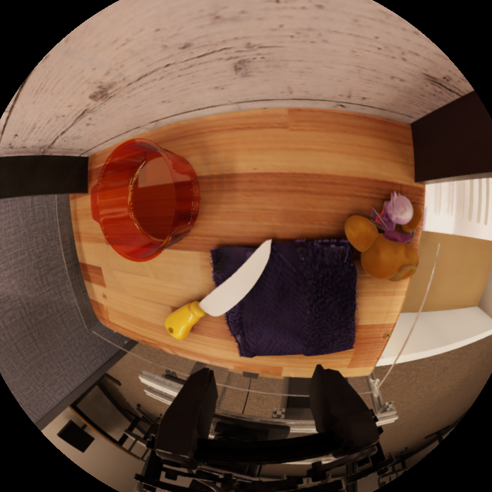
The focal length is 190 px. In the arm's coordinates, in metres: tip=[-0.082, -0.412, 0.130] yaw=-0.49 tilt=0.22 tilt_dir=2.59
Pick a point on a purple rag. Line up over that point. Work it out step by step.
Purple rag: pixel (305, 312)
Going straight down, the gripper lands at: (275, 315)
Offset right in the image ≈ 0.023 m
Offset up in the image ≈ 0.008 m
Image right, in the arm's axes = (cos(yaw), sin(yaw)) = (cos(-0.49), sin(-0.49)) = (0.882, -0.471)
Image up, in the arm's axes = (-sin(yaw), cos(yaw)) = (0.471, 0.882)
Move = offset right · image right + offset up · image up = 0.023 · (0.882, -0.471) + 0.008 · (0.471, 0.882) = (0.024, -0.004) m
New position = tip + move = (-0.082, -0.412) + (0.024, -0.004) = (-0.058, -0.416) m
Distance to move = √(0.024² + (-0.004)²) = 0.024 m
Lined up already (within 0.02 m)? 0.024 ≥ 0.02, so no
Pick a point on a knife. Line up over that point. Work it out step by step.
Knife: pixel (234, 293)
Going straight down, the gripper lands at: (275, 315)
Offset right in the image ≈ -0.031 m
Offset up in the image ≈ 0.018 m
Image right, in the arm's axes = (cos(yaw), sin(yaw)) = (cos(-0.49), sin(-0.49)) = (0.882, -0.471)
Image up, in the arm's axes = (-sin(yaw), cos(yaw)) = (0.471, 0.882)
Move = offset right · image right + offset up · image up = -0.031 · (0.882, -0.471) + 0.018 · (0.471, 0.882) = (-0.019, 0.030) m
New position = tip + move = (-0.082, -0.412) + (-0.019, 0.030) = (-0.101, -0.382) m
Distance to move = √((-0.019)² + 0.030²) = 0.036 m
Lined up already (within 0.02 m)? 0.036 ≥ 0.02, so no
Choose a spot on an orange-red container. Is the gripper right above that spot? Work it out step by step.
Orange-red container: pixel (145, 173)
Going straight down, the gripper lands at: (275, 315)
Offset right in the image ≈ -0.113 m
Offset up in the image ≈ 0.113 m
Image right, in the arm's axes = (cos(yaw), sin(yaw)) = (cos(-0.49), sin(-0.49)) = (0.882, -0.471)
Image up, in the arm's axes = (-sin(yaw), cos(yaw)) = (0.471, 0.882)
Move = offset right · image right + offset up · image up = -0.113 · (0.882, -0.471) + 0.113 · (0.471, 0.882) = (-0.046, 0.153) m
New position = tip + move = (-0.082, -0.412) + (-0.046, 0.153) = (-0.128, -0.259) m
Distance to move = √((-0.046)² + 0.153²) = 0.160 m
Lined up (within 0.02 m)? 0.160 ≥ 0.02, so no
